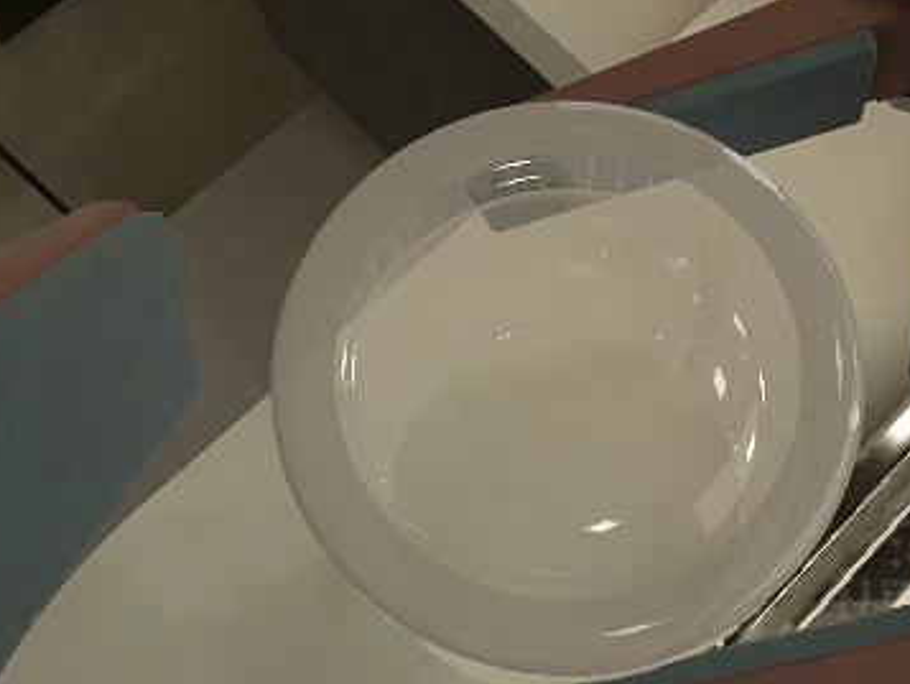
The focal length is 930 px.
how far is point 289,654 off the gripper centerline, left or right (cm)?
My estimate is 8.2 cm left.

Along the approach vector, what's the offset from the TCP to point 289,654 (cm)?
11.4 cm along the approach axis.

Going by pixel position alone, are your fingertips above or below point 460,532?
The fingertips appear above point 460,532 in the shot.

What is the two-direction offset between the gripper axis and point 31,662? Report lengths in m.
You'd move 0.159 m left and 0.160 m down.

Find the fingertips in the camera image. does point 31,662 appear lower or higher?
In the camera image, point 31,662 appears lower than the fingertips.

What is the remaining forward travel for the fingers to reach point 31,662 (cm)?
Estimated 11.3 cm.

